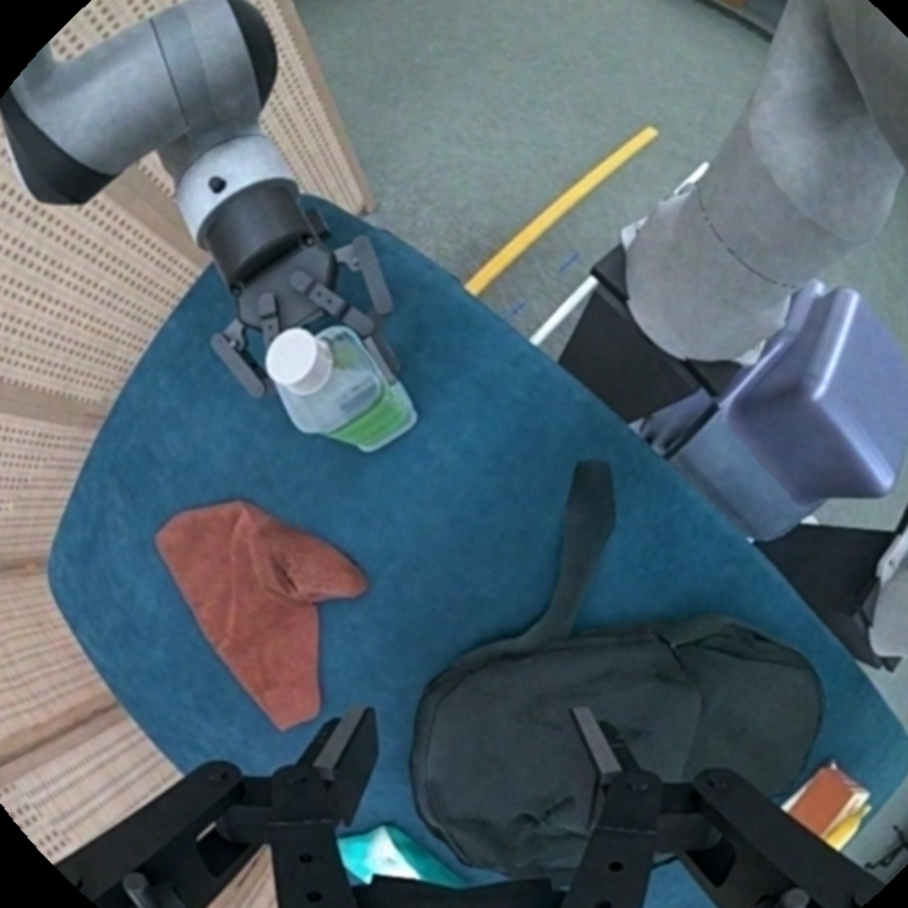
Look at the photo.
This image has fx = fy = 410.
Operator: Which gripper-frame move puts the fingers right at the plastic bottle at <334, 409>?
Robot: Left by 8.0cm, up by 12.4cm and forward by 10.8cm
Operator: How far left or right, up or down, and forward or back must the fingertips move to reach the reddish-brown cloth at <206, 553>?
Robot: Left by 27.8cm, up by 0.7cm and forward by 24.1cm
Operator: The point at <748, 161>: nearer than 70cm to the end effector's fingertips? Reply YES or NO.
Robot: YES
Operator: Compute the distance along the gripper's forward axis from the finger tips to the point at <216, 379>.
Robot: ~24.4cm
